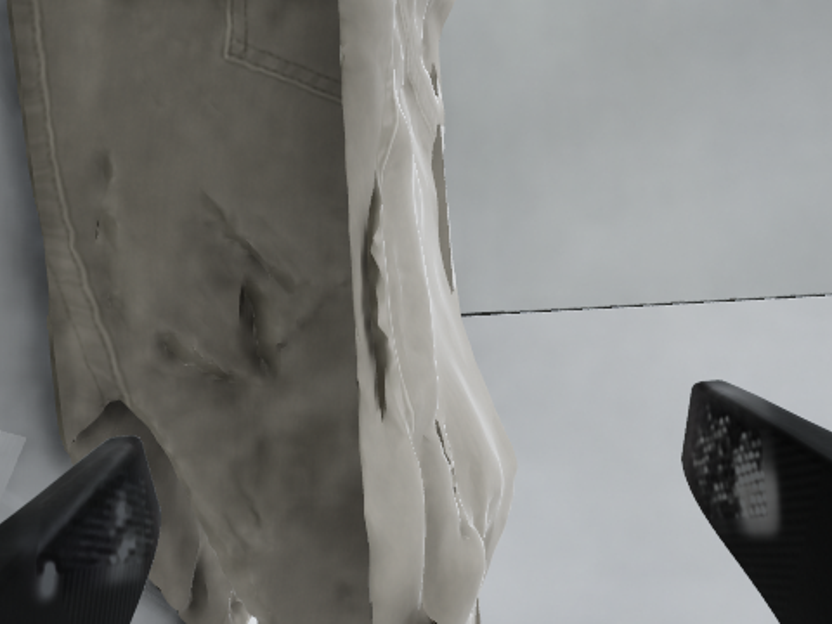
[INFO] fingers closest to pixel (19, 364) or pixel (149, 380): pixel (149, 380)
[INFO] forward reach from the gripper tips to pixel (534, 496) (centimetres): 29.0
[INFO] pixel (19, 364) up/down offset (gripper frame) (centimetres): 3.0 down
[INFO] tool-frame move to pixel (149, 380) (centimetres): 8.6 left, 4.1 down, 9.8 forward
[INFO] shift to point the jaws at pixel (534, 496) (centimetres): 11.9 right, 26.7 down
